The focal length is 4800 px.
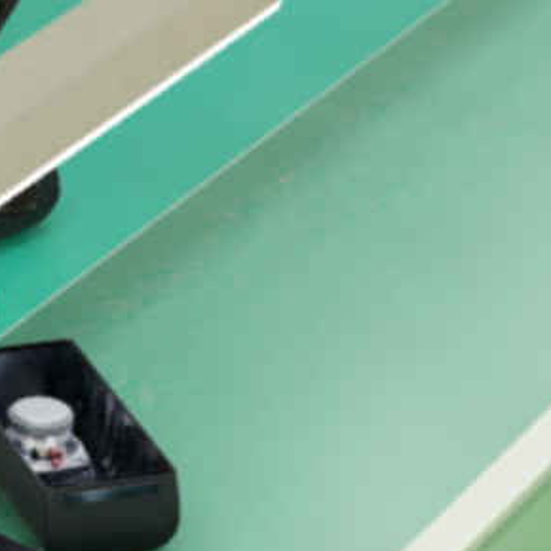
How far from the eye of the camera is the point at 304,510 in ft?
11.146

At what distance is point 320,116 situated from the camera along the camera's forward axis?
4.026 meters

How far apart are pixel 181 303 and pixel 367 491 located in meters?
0.322

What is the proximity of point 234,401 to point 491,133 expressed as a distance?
56.0cm

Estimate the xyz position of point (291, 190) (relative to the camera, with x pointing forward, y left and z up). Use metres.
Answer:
(3.888, -0.013, 0.068)

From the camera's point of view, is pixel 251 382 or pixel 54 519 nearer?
pixel 54 519

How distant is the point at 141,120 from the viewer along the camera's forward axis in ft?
13.102

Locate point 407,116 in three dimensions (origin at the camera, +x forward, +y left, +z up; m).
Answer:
(4.038, -0.111, 0.133)

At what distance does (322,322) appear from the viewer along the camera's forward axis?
12.050ft

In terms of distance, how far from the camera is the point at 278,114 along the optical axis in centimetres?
402.2

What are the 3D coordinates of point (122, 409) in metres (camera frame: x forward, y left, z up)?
(3.383, 0.108, -0.095)

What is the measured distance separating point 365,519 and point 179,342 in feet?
0.976

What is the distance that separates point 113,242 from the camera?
3776 mm

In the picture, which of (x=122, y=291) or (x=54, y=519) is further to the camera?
(x=122, y=291)

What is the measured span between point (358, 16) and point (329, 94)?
6.94 inches

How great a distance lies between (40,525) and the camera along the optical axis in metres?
3.278

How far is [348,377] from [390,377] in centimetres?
3.2

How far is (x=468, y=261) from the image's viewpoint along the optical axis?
12.428 feet

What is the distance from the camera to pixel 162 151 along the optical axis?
12.928 feet

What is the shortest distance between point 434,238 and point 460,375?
0.241m
